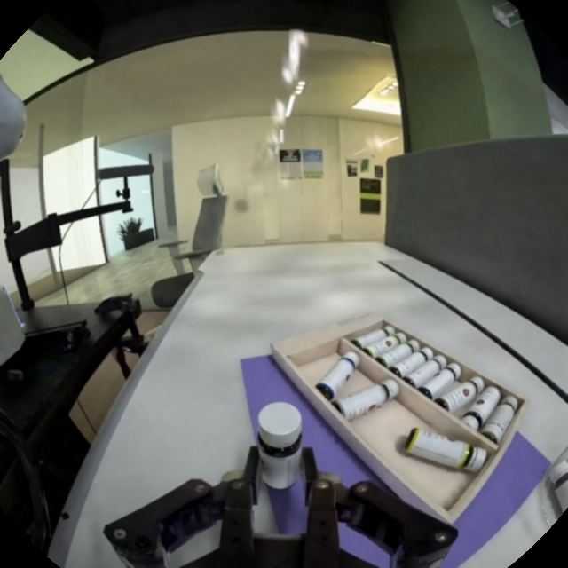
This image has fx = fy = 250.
deeper of the chair seen at 203,240 and the white bottle seen at 286,471 ... the chair
depth excess of point 552,213 over point 314,494 ... 195 mm
point 298,531 distance from the chair seen at 203,240 ... 1760 mm
distance from point 552,213 to the white bottle seen at 286,471 ... 625 mm
true distance point 169,287 to point 425,401 ... 1553 mm
